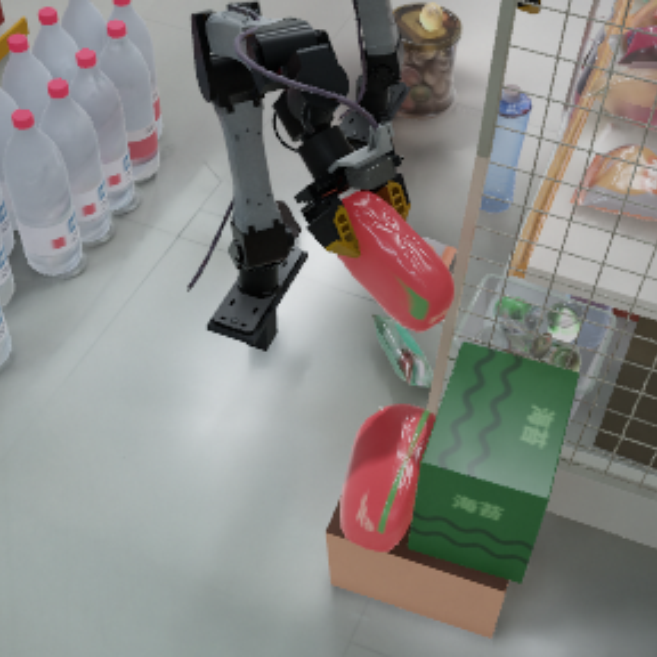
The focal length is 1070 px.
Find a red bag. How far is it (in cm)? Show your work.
Position in the image: (402, 295)
Opposite edges: (349, 217), (444, 317)
Size in pixels = sqrt((444 - 349)^2 + (317 - 217)^2) = 138 px
Actual size ≈ 15.7 cm
Distance = focal length * actual size / size in pixels = 1070 * 15.7 / 138 = 121.7 cm
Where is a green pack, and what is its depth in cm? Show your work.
Position in the image: (512, 407)
Opposite edges: (459, 565), (522, 356)
Size in pixels = sqrt((522 - 459)^2 + (565 - 356)^2) = 218 px
Actual size ≈ 28.1 cm
Distance = focal length * actual size / size in pixels = 1070 * 28.1 / 218 = 137.9 cm
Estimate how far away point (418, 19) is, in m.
2.160
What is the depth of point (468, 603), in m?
1.416
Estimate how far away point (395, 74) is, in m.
1.912
